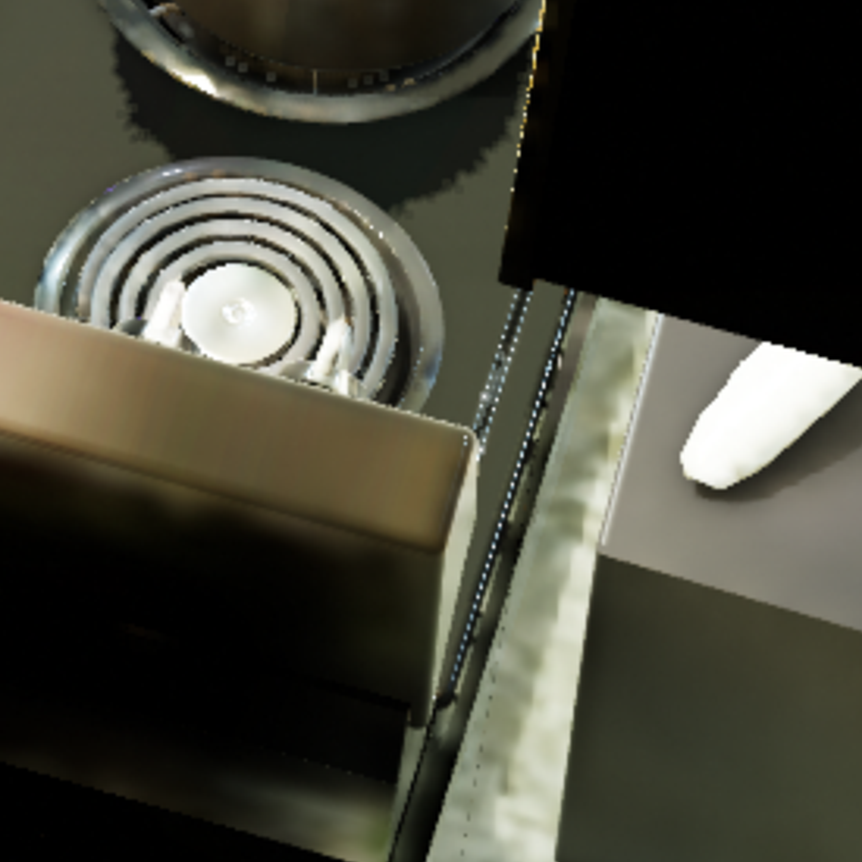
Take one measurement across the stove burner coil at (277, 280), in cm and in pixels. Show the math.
Real size ≈ 14.2 cm
Edges: (103, 232), (397, 313)
Apparent size = √((397 - 103)² + (313 - 232)²) = 305 px
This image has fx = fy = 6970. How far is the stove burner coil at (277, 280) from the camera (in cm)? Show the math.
Depth = focal length × real size / apparent size = 6970 × 14.2 / 305 = 324.5 cm
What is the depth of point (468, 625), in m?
3.145
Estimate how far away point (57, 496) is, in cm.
289.7
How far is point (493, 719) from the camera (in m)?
3.187
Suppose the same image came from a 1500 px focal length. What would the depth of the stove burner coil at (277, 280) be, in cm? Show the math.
Depth = focal length × real size / apparent size = 1500 × 14.2 / 305 = 69.8 cm
